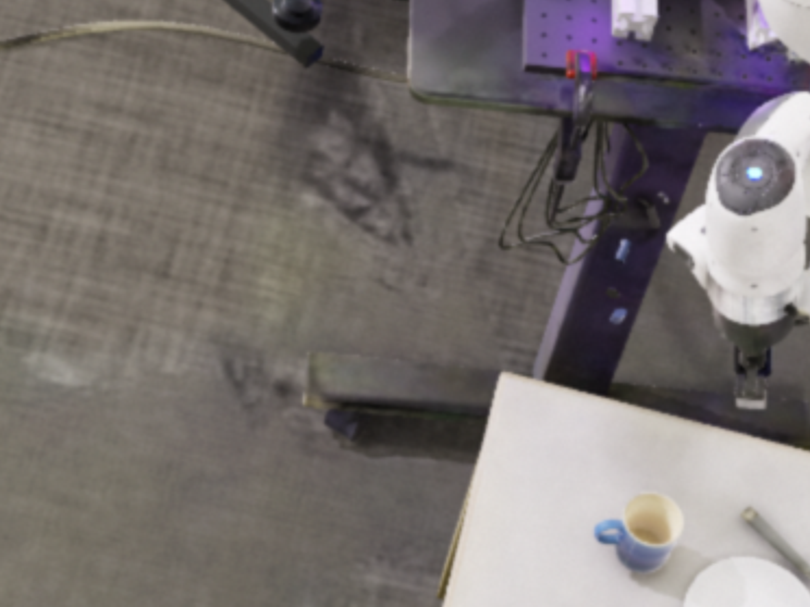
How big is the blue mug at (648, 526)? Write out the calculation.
Actual span ~ 8.4 cm
Edges: (616, 559), (674, 500)
Span in pixels = sqrt((674 - 616)**2 + (559 - 500)**2) = 83 px
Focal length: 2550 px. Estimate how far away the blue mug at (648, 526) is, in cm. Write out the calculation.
Depth = focal length * actual span / span in pixels = 2550 * 8.4 / 83 = 258.1 cm
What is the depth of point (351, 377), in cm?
306.0
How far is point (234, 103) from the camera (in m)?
3.344
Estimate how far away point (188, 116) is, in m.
3.320
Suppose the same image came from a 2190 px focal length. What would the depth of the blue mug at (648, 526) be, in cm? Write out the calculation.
Depth = focal length * actual span / span in pixels = 2190 * 8.4 / 83 = 221.6 cm
